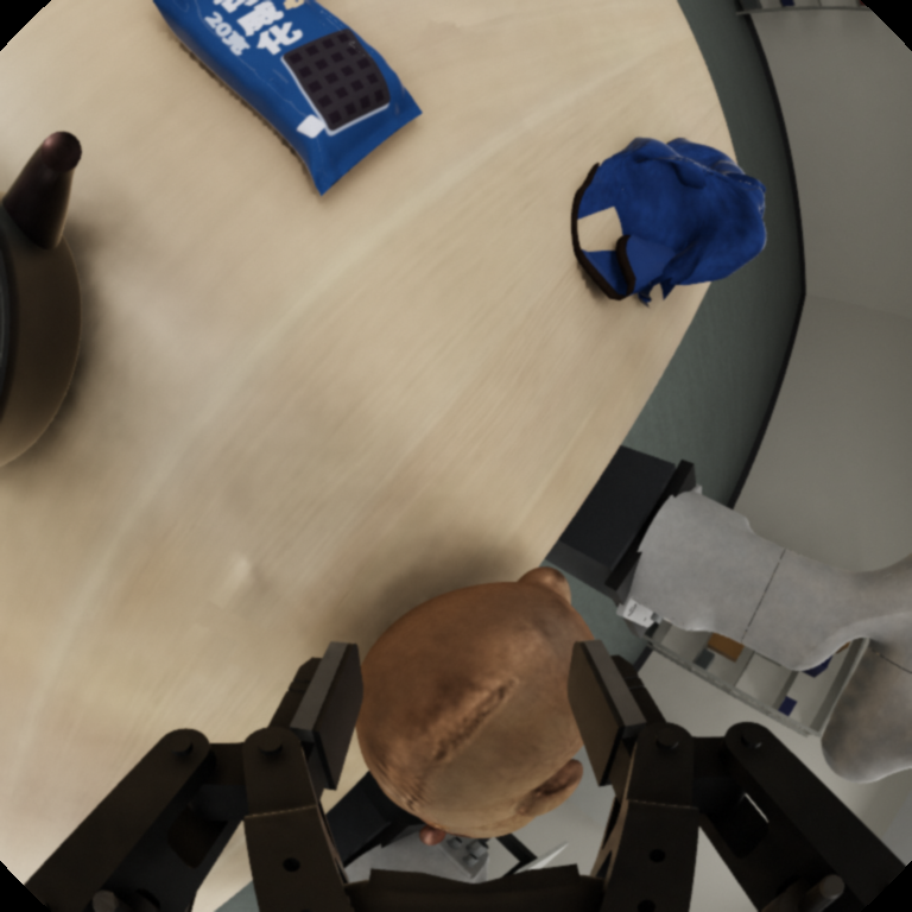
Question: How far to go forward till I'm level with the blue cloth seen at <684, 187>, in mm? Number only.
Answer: 160

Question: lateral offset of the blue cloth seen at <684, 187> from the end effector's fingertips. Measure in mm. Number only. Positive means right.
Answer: 161

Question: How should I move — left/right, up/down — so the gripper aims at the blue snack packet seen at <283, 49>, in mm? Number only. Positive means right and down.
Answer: -63, -203

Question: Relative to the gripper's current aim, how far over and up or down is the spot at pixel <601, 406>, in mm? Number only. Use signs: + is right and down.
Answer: 103, -65

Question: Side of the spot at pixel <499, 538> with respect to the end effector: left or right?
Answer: right

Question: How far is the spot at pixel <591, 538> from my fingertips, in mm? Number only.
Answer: 350

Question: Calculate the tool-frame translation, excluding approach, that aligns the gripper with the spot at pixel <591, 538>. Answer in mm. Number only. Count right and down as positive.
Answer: 142, 79

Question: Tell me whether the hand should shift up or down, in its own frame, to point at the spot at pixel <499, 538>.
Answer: down

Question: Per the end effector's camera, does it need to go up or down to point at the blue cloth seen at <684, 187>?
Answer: up

